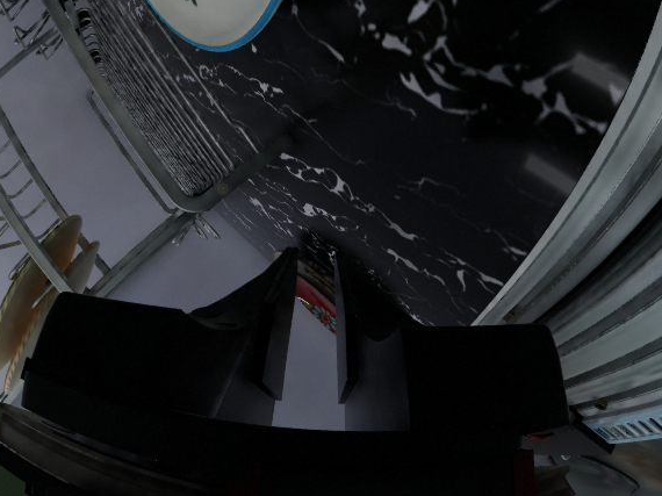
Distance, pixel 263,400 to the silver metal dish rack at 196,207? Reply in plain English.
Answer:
The distance is about 146 mm.
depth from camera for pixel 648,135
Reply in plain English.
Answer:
Maybe 75 mm.
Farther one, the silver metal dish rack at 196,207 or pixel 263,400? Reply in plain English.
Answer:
The silver metal dish rack at 196,207, I'd say.
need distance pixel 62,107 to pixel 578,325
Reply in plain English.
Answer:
Straight line: 780 mm.
